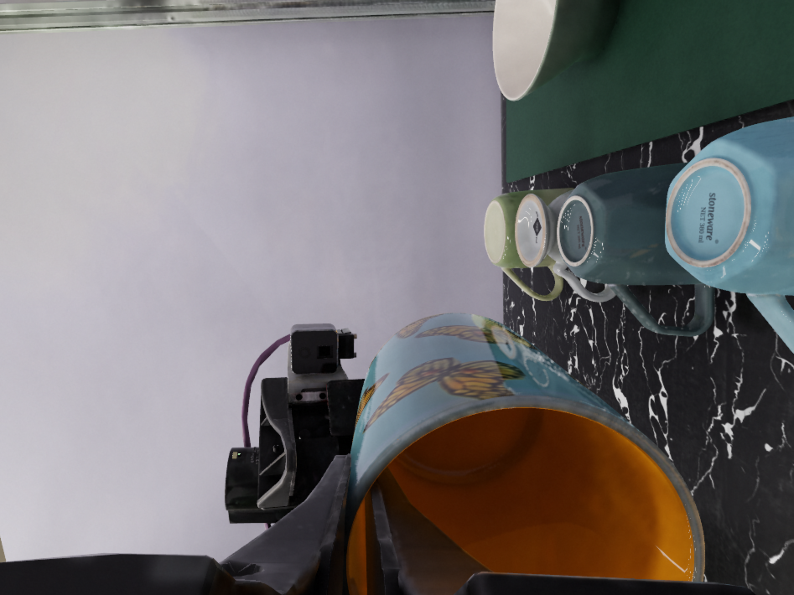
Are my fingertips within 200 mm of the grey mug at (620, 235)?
nope
